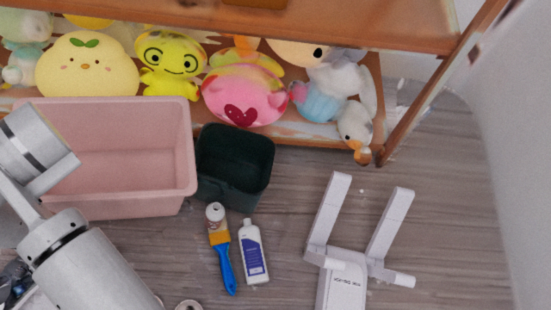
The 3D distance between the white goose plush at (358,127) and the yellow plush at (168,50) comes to 44.8 cm.
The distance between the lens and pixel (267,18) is 85.7 cm.
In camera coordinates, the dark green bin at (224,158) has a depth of 116.2 cm.
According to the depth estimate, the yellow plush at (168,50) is 104.6 cm from the camera.
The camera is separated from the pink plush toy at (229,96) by 105.6 cm.
